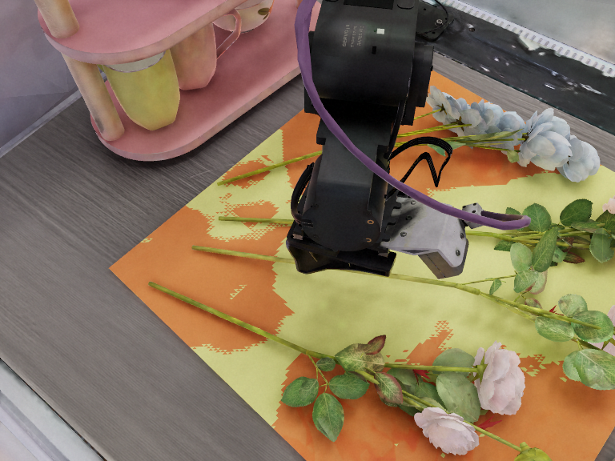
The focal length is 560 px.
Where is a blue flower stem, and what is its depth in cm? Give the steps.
Location: (539, 137)
Edges: (430, 112), (597, 153)
Size in the image = sqrt((597 - 430)^2 + (153 - 112)^2) = 172 px
Actual size ≈ 21.3 cm
Distance = focal length * actual size / size in the image = 560 * 21.3 / 172 = 69.3 cm
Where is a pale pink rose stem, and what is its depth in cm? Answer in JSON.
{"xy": [440, 410], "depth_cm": 50.5}
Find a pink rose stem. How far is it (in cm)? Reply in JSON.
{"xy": [592, 330], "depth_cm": 55.7}
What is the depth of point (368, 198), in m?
0.37
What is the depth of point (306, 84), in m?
0.32
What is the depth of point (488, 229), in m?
0.68
